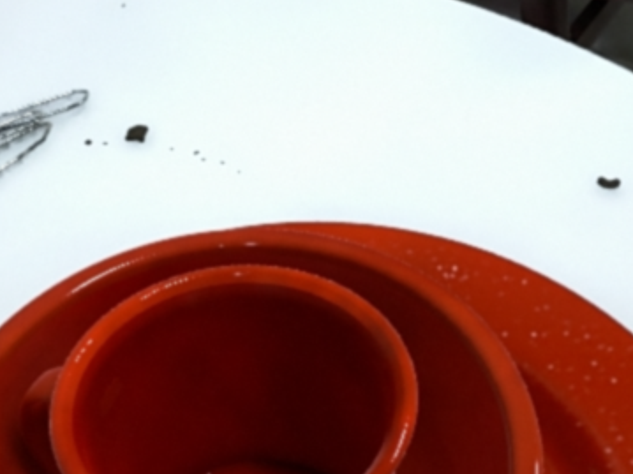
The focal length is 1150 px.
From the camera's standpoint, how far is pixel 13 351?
0.338 meters

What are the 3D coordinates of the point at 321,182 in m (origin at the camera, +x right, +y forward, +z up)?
(0.002, 0.512, 0.024)

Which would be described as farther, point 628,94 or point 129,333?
point 628,94

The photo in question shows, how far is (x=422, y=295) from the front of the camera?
0.344 m

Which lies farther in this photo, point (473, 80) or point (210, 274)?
point (473, 80)

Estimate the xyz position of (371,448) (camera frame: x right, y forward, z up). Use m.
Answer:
(0.016, 0.332, -0.060)

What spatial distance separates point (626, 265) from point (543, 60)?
0.503 feet

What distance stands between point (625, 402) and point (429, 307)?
0.268 ft

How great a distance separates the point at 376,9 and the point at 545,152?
149 mm

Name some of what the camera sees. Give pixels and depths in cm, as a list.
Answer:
- red mug (302, 441): 36.0 cm

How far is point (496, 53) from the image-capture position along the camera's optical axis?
0.590m

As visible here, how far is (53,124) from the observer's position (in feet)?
1.799

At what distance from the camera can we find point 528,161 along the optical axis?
0.521 m

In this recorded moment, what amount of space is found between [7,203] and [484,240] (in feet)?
0.680

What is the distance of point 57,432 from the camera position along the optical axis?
281 mm

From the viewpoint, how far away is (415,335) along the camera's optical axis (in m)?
0.351

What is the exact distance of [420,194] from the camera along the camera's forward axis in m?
0.505

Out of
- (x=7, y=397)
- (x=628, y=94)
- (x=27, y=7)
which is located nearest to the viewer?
(x=7, y=397)
